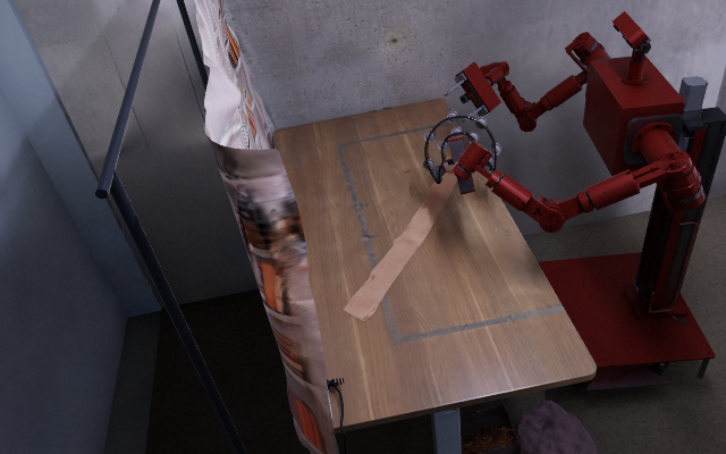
### Give me the depth of pixel column 208, row 244. Roughly is fine.
roughly 2.9 meters

### Report the depth value at pixel column 45, row 76. Roughly is fine.
roughly 2.3 meters

### Report the depth value at the tan wrap seen at column 428, row 213. Roughly is fine.
roughly 2.0 meters

### Give me the range from the camera to pixel column 425, row 428. Roughly is fine.
roughly 2.4 meters

